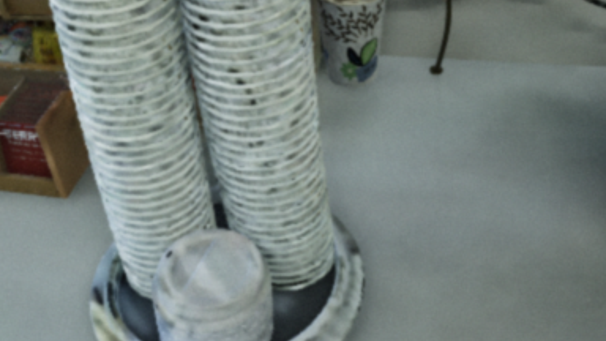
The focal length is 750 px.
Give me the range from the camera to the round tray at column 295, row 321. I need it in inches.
24.8
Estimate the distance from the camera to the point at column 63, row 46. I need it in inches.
19.7
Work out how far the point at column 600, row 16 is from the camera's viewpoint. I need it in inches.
33.7
